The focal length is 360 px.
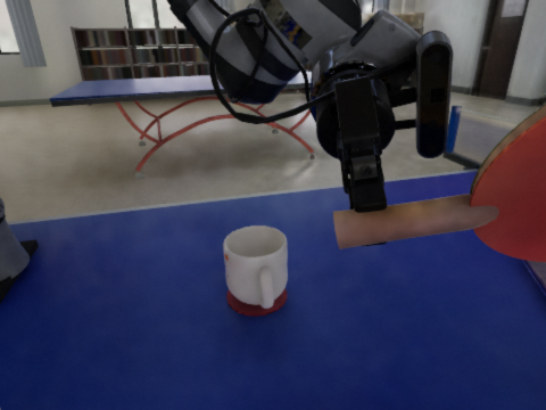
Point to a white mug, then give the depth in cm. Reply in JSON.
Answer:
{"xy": [254, 259], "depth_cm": 46.3}

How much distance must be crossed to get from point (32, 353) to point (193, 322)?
0.198 metres

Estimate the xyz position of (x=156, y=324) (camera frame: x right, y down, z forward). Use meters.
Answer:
(-0.159, 0.162, 0.488)

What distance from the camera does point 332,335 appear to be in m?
0.463

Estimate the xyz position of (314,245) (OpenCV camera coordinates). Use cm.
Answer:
(7.7, 7.5, 66.9)

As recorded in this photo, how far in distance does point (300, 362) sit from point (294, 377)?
0.022m

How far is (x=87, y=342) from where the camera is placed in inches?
18.09

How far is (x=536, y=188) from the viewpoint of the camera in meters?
0.216

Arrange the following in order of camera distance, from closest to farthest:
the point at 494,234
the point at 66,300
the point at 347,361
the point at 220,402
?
the point at 494,234 < the point at 220,402 < the point at 347,361 < the point at 66,300

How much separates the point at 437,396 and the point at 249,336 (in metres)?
0.223

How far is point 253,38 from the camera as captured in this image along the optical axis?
0.410 metres

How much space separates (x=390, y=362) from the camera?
42.2 centimetres

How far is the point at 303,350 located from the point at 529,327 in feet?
0.981

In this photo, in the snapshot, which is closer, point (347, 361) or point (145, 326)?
point (347, 361)

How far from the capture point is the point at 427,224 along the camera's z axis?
23.6cm

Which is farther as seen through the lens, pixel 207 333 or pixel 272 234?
pixel 272 234

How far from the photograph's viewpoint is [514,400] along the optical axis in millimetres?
376

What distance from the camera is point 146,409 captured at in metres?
0.373
